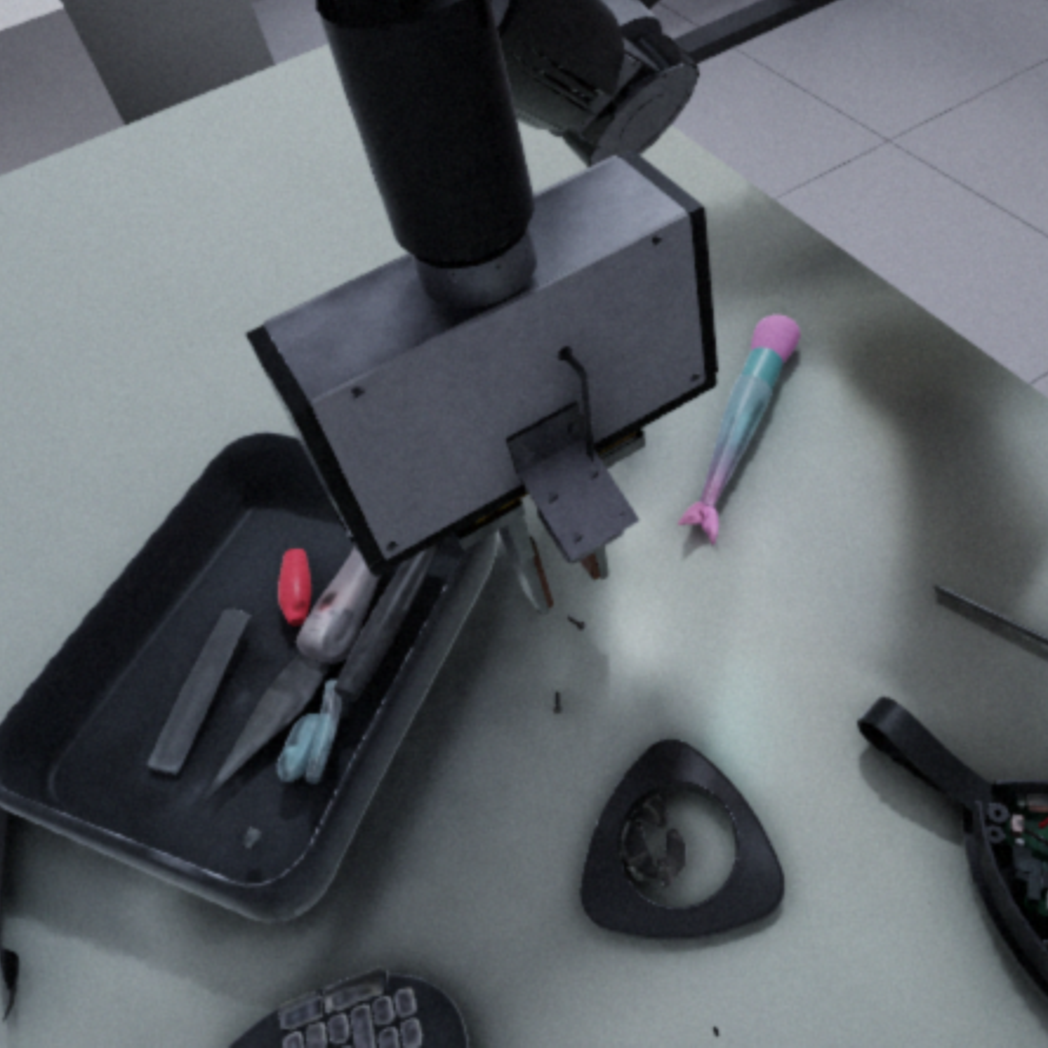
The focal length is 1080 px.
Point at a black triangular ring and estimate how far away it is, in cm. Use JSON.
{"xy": [757, 884], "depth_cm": 39.0}
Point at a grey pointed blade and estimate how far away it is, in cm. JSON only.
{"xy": [286, 705], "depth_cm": 45.7}
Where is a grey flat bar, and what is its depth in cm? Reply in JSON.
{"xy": [227, 627], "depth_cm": 48.7}
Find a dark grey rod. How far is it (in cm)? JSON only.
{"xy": [385, 618], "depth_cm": 46.6}
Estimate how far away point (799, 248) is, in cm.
64.3
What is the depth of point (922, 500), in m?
0.505
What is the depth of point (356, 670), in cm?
45.0
